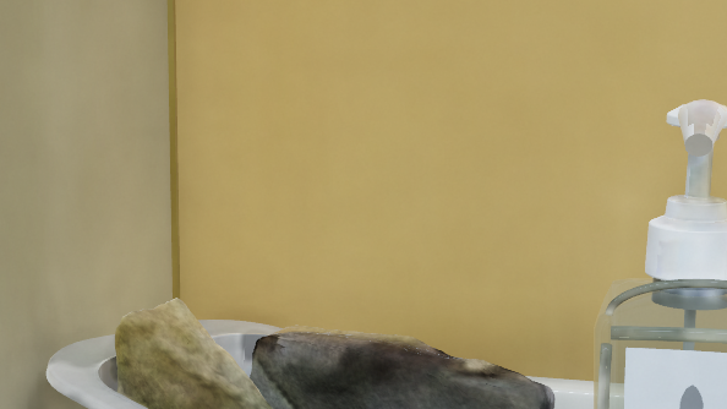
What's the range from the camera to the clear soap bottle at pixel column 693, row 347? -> 384 millimetres
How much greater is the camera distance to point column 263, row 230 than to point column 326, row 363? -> 102 millimetres
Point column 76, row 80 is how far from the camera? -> 530 millimetres
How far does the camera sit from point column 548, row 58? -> 539 millimetres
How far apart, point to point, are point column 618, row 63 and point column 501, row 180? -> 80 millimetres
